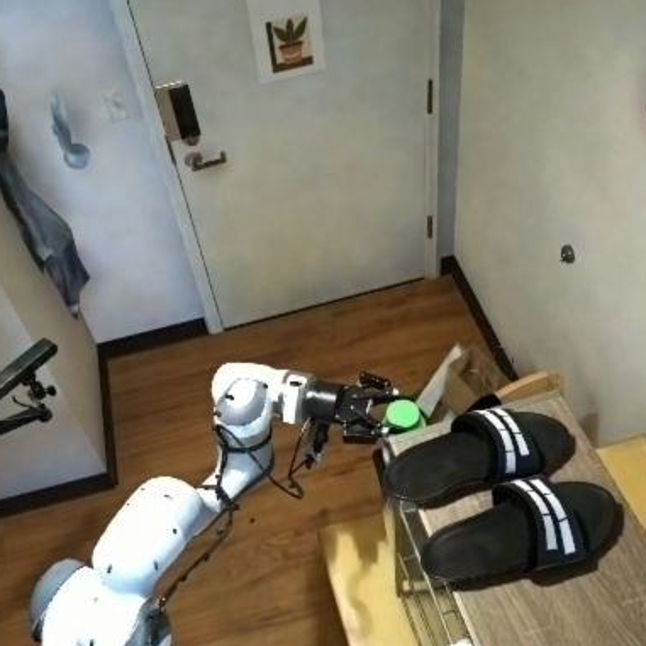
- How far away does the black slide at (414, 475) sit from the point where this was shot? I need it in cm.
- around 126 cm
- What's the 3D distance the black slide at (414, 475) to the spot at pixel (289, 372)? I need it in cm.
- around 31 cm
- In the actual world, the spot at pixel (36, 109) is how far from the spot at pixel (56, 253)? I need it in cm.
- around 47 cm
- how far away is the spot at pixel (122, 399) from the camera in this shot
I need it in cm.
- around 317 cm
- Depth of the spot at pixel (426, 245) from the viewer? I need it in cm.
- around 326 cm
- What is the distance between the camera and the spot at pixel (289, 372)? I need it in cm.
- around 145 cm
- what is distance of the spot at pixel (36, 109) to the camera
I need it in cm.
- around 241 cm
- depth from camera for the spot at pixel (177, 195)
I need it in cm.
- around 277 cm
